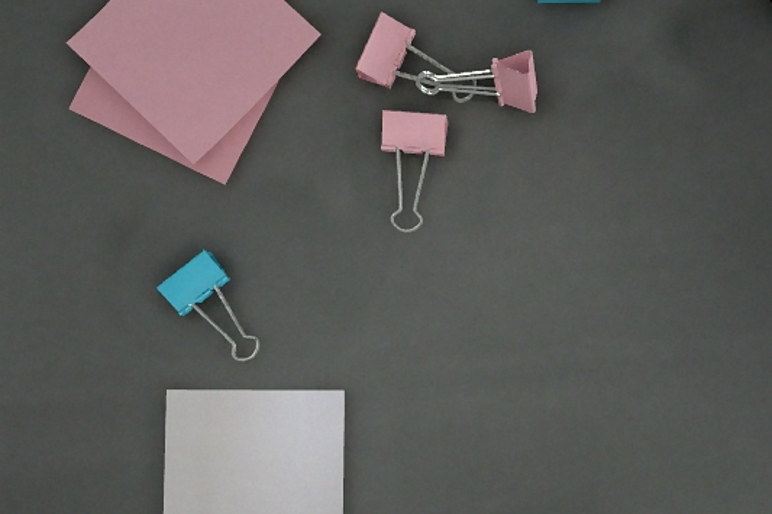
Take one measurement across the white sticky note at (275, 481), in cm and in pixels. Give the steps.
Physical size ≈ 7.2 cm
Opposite edges: (163, 480), (342, 482)
Size in the image = sqrt((342 - 163)^2 + (482 - 480)^2) = 179 px
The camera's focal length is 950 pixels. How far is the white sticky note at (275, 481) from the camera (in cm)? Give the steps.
Depth = focal length * physical size / size in the image = 950 * 7.2 / 179 = 38.2 cm
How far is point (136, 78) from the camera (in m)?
0.387
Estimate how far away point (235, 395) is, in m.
0.380
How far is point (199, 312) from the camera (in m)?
0.378
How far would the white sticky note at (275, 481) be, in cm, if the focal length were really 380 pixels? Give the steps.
Depth = focal length * physical size / size in the image = 380 * 7.2 / 179 = 15.3 cm
